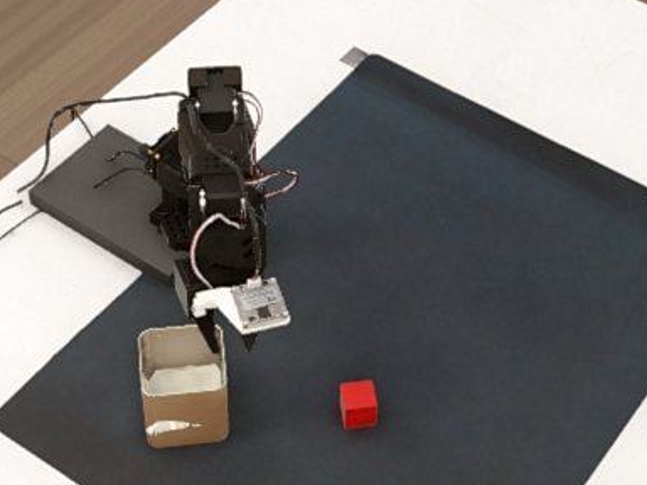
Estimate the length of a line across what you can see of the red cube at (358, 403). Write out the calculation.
True span ≈ 4.0 cm
Endpoints: (356, 382), (361, 425)
Span in pixels = √((361 - 356)² + (425 - 382)²) = 43 px
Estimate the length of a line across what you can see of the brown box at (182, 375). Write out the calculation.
True span ≈ 10.8 cm
Endpoints: (178, 326), (189, 444)
Span in pixels = √((189 - 178)² + (444 - 326)²) = 119 px
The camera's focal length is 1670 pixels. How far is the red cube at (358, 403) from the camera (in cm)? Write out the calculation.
Depth = focal length · true span / span in pixels = 1670 · 4.0 / 43 = 155.3 cm
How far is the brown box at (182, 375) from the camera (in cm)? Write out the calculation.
Depth = focal length · true span / span in pixels = 1670 · 10.8 / 119 = 151.6 cm
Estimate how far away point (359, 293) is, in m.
1.678
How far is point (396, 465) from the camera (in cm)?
153.4
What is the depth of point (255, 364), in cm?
161.0
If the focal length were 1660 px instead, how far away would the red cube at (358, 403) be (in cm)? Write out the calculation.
Depth = focal length · true span / span in pixels = 1660 · 4.0 / 43 = 154.4 cm
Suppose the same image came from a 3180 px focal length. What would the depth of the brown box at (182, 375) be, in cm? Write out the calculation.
Depth = focal length · true span / span in pixels = 3180 · 10.8 / 119 = 288.6 cm
